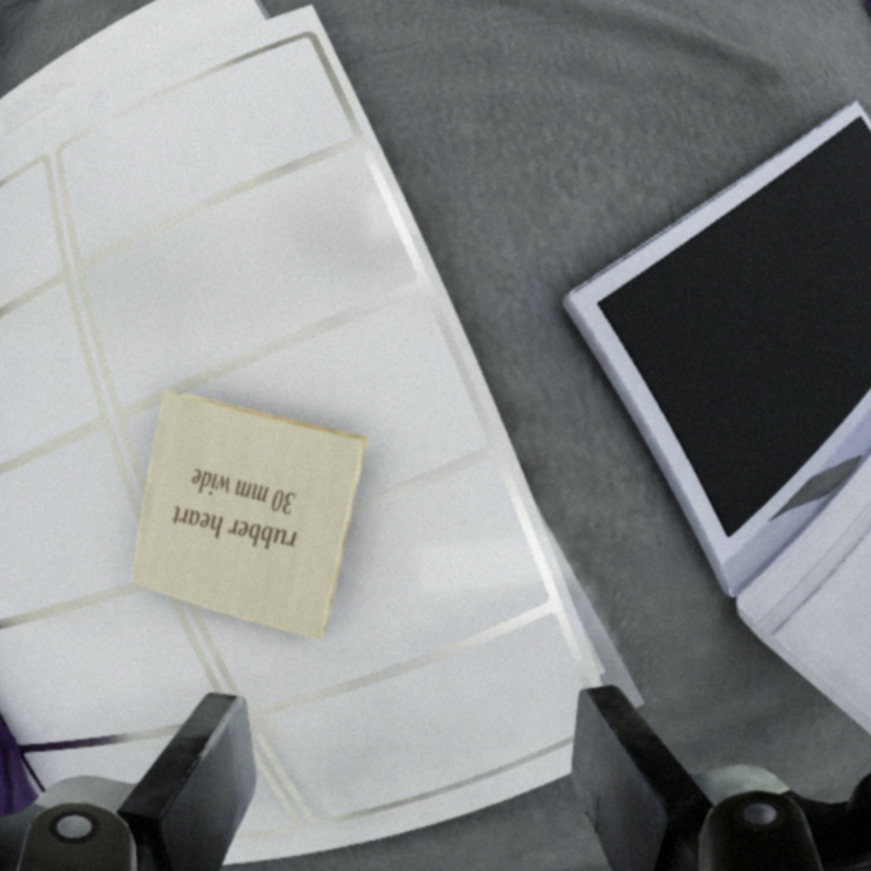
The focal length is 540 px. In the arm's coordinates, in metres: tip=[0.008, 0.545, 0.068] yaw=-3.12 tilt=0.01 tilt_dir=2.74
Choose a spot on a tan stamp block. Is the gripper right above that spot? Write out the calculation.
Tan stamp block: pixel (242, 504)
Spot straight below the gripper: (405, 621)
Offset right in the image: about -0.038 m
Offset up in the image: about 0.038 m
Image right, in the arm's axes = (cos(yaw), sin(yaw)) = (cos(-3.12), sin(-3.12)) = (-1.000, -0.022)
Image up, in the arm's axes = (-sin(yaw), cos(yaw)) = (0.022, -1.000)
Move = offset right * image right + offset up * image up = -0.038 * (-1.000, -0.022) + 0.038 * (0.022, -1.000) = (0.039, -0.037) m
Target = tip + move = (0.008, 0.545) + (0.039, -0.037) = (0.047, 0.508) m
Length of the move = sqrt(0.039^2 + (-0.037)^2) = 0.054 m
Lined up (within 0.02 m)? 0.054 >= 0.02, so no
